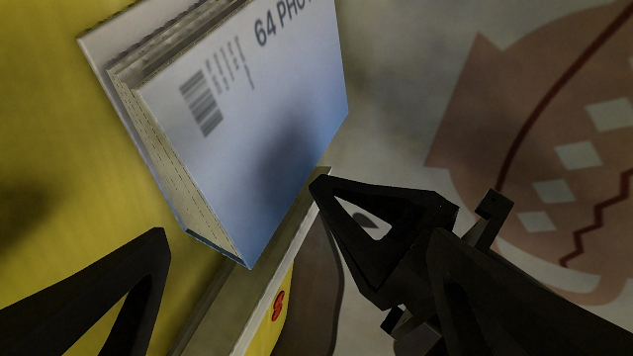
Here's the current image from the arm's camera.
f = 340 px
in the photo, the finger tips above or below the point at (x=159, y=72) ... Below.
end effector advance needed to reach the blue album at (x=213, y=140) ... 0.05 metres.
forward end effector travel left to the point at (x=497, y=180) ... 0.14 metres.
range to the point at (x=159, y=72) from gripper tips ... 0.08 metres.
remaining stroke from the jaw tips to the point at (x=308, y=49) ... 0.13 metres.
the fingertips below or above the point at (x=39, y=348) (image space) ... Above.
